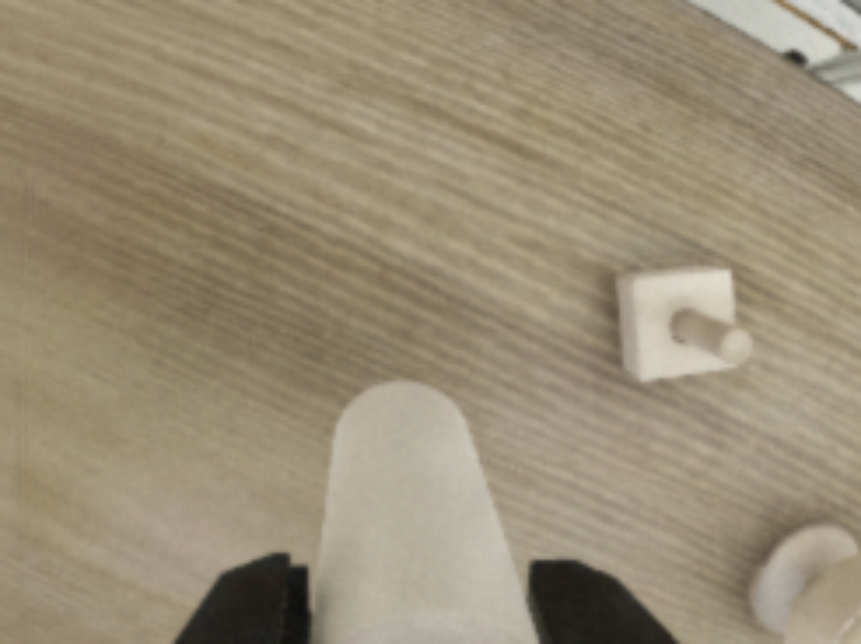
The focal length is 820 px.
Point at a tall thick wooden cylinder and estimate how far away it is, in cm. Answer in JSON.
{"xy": [407, 554], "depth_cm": 9.7}
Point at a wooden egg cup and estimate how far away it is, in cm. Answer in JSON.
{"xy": [789, 596], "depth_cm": 23.0}
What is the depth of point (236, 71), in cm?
22.4
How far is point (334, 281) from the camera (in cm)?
23.2
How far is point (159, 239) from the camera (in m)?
0.232
